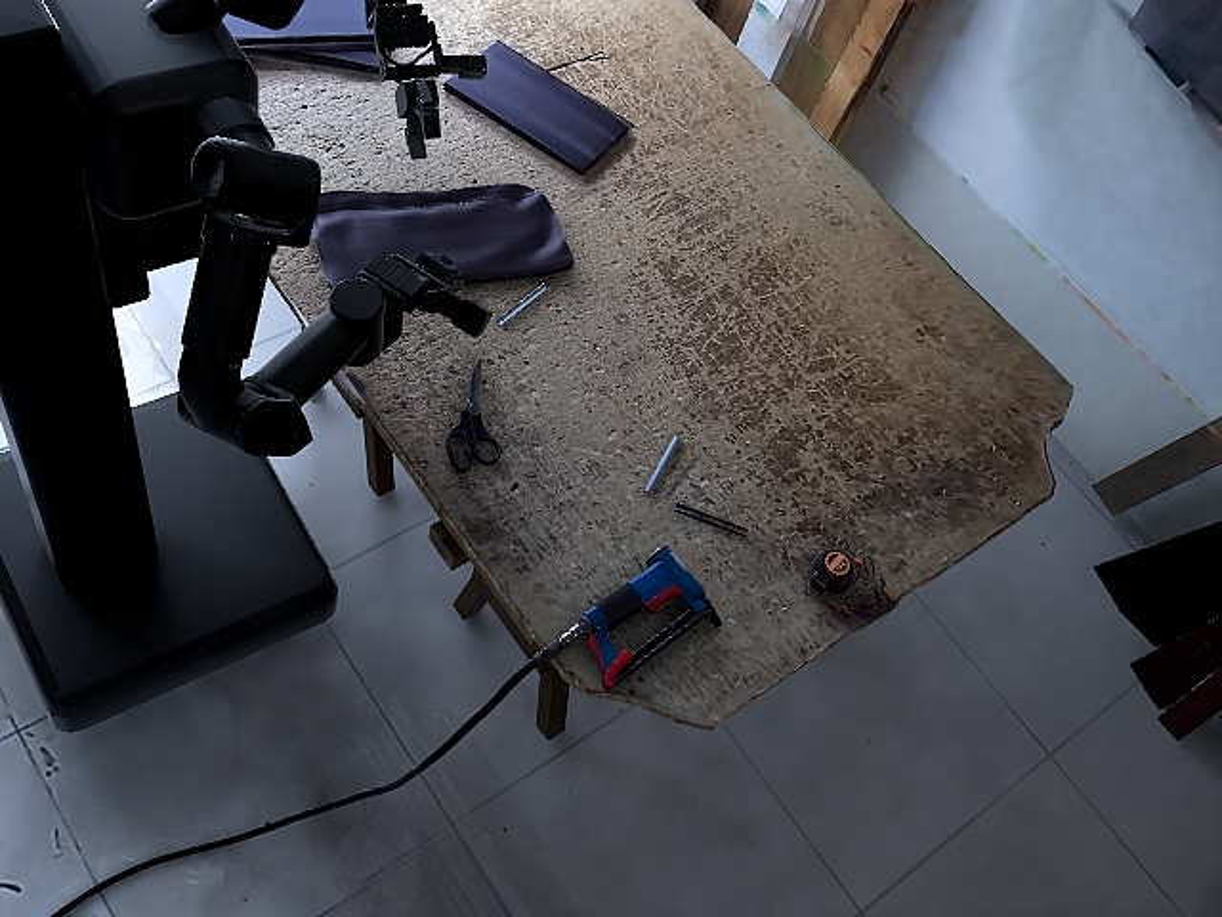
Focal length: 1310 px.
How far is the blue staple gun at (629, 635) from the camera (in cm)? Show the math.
Actual size ≈ 11.4 cm
Edge pixels: (599, 601), (651, 660)
Size in the image = sqrt((651 - 599)^2 + (660 - 601)^2) = 79 px
Distance from the camera = focal length * actual size / size in the image = 1310 * 11.4 / 79 = 189.0 cm
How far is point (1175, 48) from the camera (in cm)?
265.0
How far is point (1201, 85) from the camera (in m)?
2.635
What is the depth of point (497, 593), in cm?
199.2
